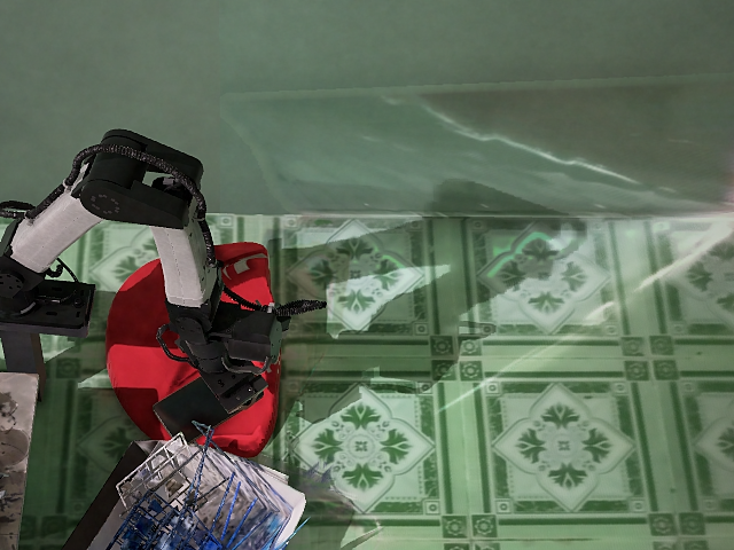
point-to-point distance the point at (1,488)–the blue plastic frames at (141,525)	0.21 m
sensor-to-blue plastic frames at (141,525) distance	2.23 m
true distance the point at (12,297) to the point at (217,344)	0.27 m
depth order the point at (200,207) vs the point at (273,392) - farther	the point at (273,392)
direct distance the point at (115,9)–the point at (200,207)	0.44 m
